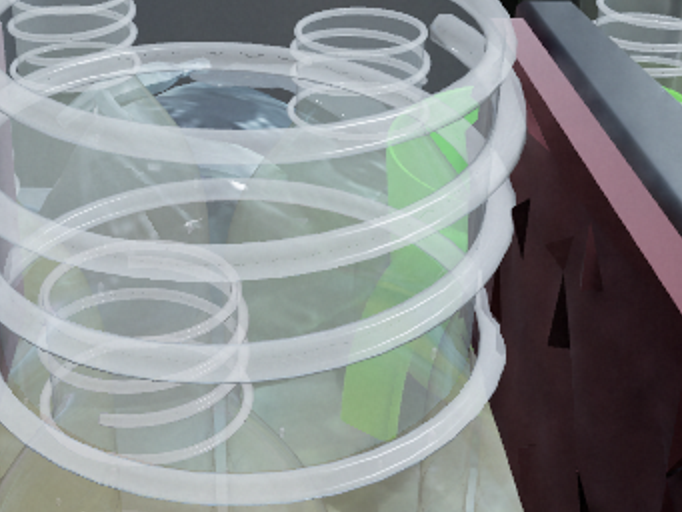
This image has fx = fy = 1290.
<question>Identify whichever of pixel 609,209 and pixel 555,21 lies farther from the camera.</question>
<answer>pixel 555,21</answer>
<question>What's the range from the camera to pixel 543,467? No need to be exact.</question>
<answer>7 centimeters</answer>
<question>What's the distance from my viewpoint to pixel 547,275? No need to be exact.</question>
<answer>6 centimeters</answer>
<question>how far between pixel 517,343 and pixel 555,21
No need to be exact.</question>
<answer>2 centimeters</answer>
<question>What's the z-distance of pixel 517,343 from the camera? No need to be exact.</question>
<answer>7 centimeters</answer>
